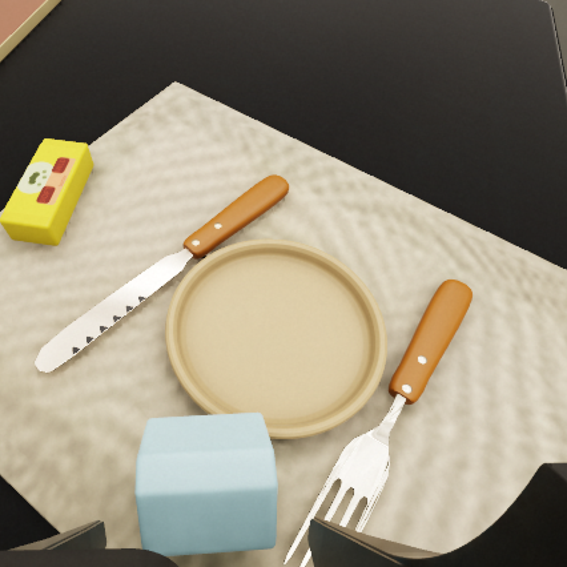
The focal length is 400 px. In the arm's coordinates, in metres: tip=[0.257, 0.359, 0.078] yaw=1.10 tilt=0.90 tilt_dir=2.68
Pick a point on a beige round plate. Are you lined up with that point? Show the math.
Beige round plate: at (292, 298)
Where the gripper would land if it went straight down: (209, 530)
Gap right in the picture ≈ 0.051 m
Gap up in the picture ≈ 0.125 m
Picture right, in the arm's axes = (cos(yaw), sin(yaw)) = (cos(1.10), sin(1.10)) = (0.454, 0.891)
Picture up, in the arm's axes = (-sin(yaw), cos(yaw)) = (-0.891, 0.454)
Move = gap right × picture right + gap up × picture up = 0.051 × (0.454, 0.891) + 0.125 × (-0.891, 0.454) = (-0.088, 0.102) m
New position = tip + move = (0.257, 0.359) + (-0.088, 0.102) = (0.169, 0.461) m
Distance to move = √((-0.088)² + 0.102²) = 0.135 m
Lined up (within 0.02 m)? 0.135 ≥ 0.02, so no
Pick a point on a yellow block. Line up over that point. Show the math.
Yellow block: at (67, 164)
Where the gripper would land if it went straight down: (209, 530)
Gap right in the picture ≈ -0.097 m
Gap up in the picture ≈ 0.223 m
Picture right, in the arm's axes = (cos(yaw), sin(yaw)) = (cos(1.10), sin(1.10)) = (0.454, 0.891)
Picture up, in the arm's axes = (-sin(yaw), cos(yaw)) = (-0.891, 0.454)
Move = gap right × picture right + gap up × picture up = -0.097 × (0.454, 0.891) + 0.223 × (-0.891, 0.454) = (-0.243, 0.015) m
New position = tip + move = (0.257, 0.359) + (-0.243, 0.015) = (0.014, 0.374) m
Distance to move = √((-0.243)² + 0.015²) = 0.243 m
Lined up before moving (within 0.02 m)? 0.243 ≥ 0.02, so no
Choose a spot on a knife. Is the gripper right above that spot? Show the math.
Knife: at (256, 202)
Where the gripper would land if it went straight down: (209, 530)
Gap right in the picture ≈ 0.033 m
Gap up in the picture ≈ 0.198 m
Picture right, in the arm's axes = (cos(yaw), sin(yaw)) = (cos(1.10), sin(1.10)) = (0.454, 0.891)
Picture up, in the arm's axes = (-sin(yaw), cos(yaw)) = (-0.891, 0.454)
Move = gap right × picture right + gap up × picture up = 0.033 × (0.454, 0.891) + 0.198 × (-0.891, 0.454) = (-0.161, 0.119) m
New position = tip + move = (0.257, 0.359) + (-0.161, 0.119) = (0.096, 0.478) m
Distance to move = √((-0.161)² + 0.119²) = 0.200 m
Lined up (within 0.02 m)? 0.200 ≥ 0.02, so no
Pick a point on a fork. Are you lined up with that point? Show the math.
Fork: at (362, 469)
Where the gripper would land if it went straight down: (209, 530)
Gap right in the picture ≈ 0.077 m
Gap up in the picture ≈ 0.026 m
Picture right, in the arm's axes = (cos(yaw), sin(yaw)) = (cos(1.10), sin(1.10)) = (0.454, 0.891)
Picture up, in the arm's axes = (-sin(yaw), cos(yaw)) = (-0.891, 0.454)
Move = gap right × picture right + gap up × picture up = 0.077 × (0.454, 0.891) + 0.026 × (-0.891, 0.454) = (0.012, 0.080) m
New position = tip + move = (0.257, 0.359) + (0.012, 0.080) = (0.269, 0.439) m
Distance to move = √(0.012² + 0.080²) = 0.081 m
Lined up (within 0.02 m)? 0.081 ≥ 0.02, so no
